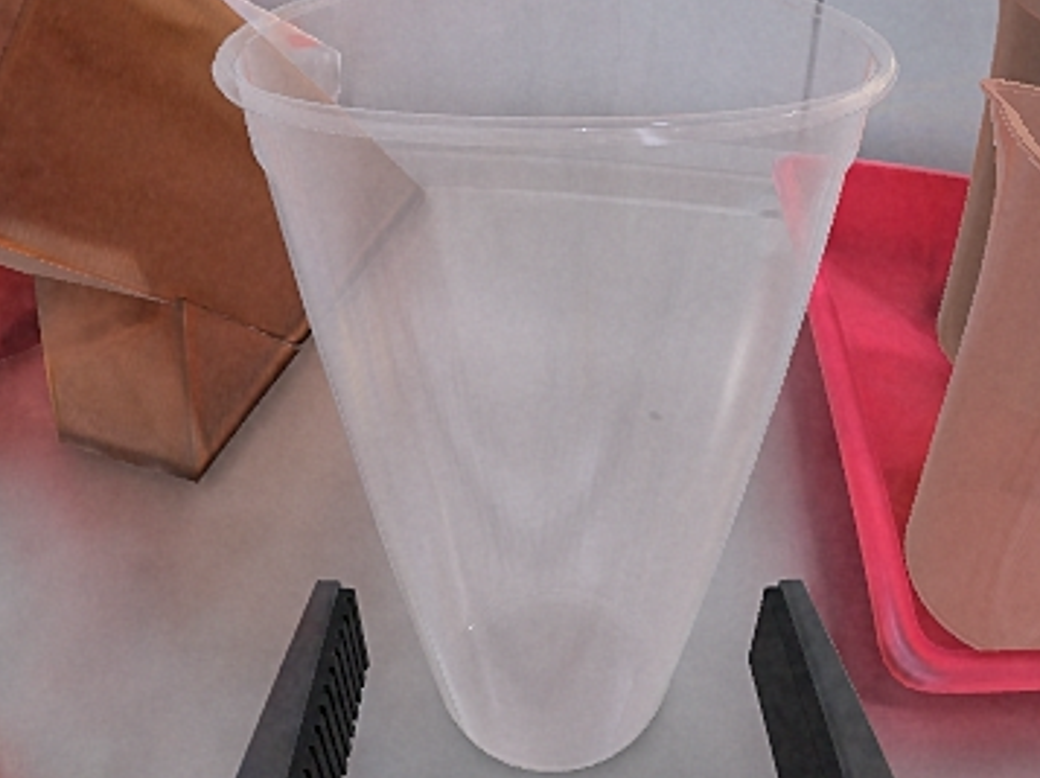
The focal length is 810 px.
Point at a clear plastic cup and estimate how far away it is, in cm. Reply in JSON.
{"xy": [566, 356], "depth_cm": 8.4}
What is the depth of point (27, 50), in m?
0.15
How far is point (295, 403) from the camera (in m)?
0.28
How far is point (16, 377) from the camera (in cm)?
29.7
